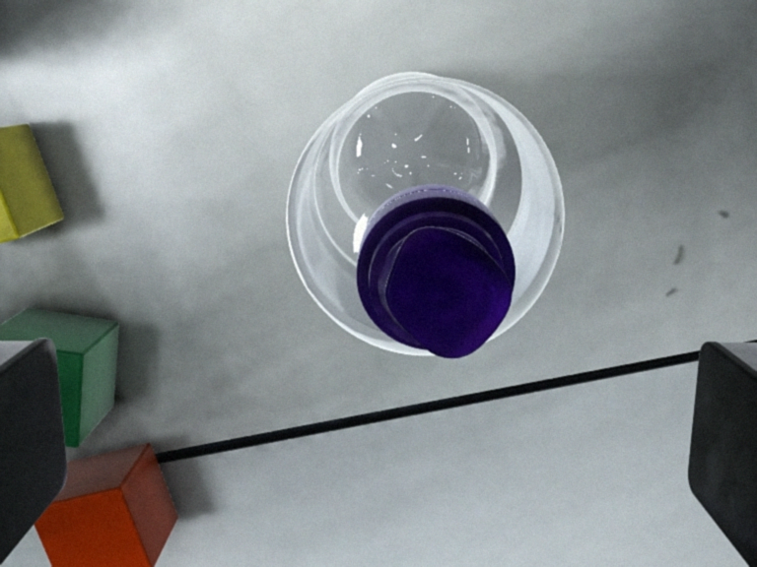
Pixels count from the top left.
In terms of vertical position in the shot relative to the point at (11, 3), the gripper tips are further down.
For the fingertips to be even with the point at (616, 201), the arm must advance 27.0 cm.
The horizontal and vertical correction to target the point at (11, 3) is 17.4 cm to the left and 8.1 cm up.
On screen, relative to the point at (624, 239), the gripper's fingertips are lower.
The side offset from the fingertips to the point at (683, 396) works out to 16.3 cm to the right.
